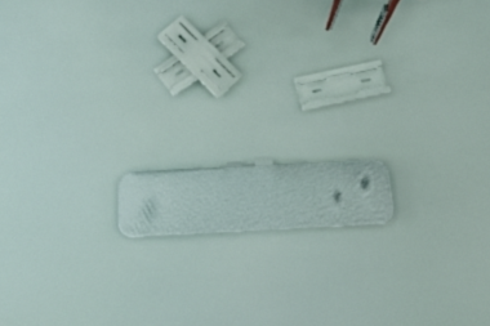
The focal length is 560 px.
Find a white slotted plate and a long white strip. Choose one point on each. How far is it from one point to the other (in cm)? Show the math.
White slotted plate: at (351, 86), depth ≈ 67.0 cm
Long white strip: at (334, 182), depth ≈ 63.2 cm
Difference in the image plane ≈ 11.2 cm
Depth difference = 67.0 - 63.2 = 3.8 cm
Straight-line distance = √(difference in the image plane² + depth difference²) = √(11.2² + 3.8²) = 11.8 cm
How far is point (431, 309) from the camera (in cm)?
60.0
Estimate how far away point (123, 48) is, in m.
0.687
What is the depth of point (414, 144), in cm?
65.2
